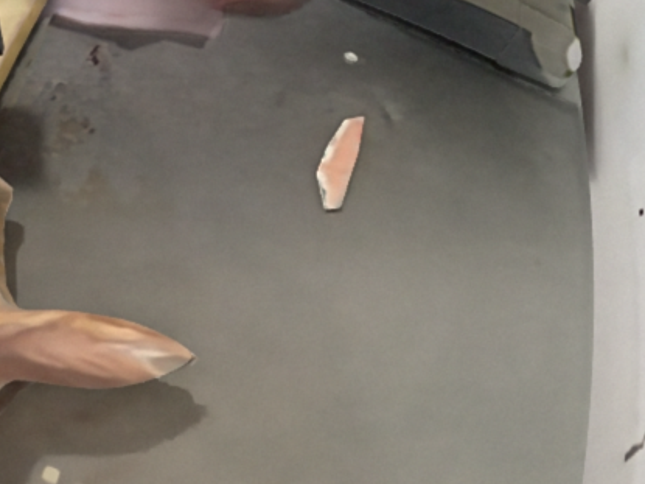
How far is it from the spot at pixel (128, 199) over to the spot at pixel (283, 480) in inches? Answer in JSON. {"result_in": 10.2}
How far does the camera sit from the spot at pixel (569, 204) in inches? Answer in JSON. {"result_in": 24.6}
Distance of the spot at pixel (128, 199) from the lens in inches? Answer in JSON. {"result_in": 19.4}
